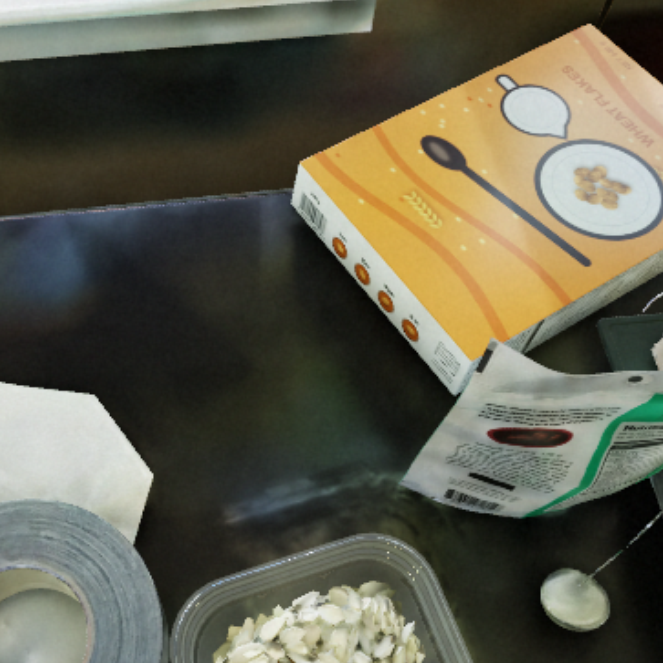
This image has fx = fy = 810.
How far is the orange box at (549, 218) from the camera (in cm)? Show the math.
Actual size ≈ 20.1 cm
Edge pixels: (467, 80), (602, 306)
Size in the image = √((602 - 467)² + (306 - 80)²) = 263 px
Depth = focal length · actual size / size in the image = 810 · 20.1 / 263 = 61.9 cm
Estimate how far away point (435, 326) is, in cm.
52.7
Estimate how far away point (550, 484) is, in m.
0.443
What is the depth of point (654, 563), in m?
0.498
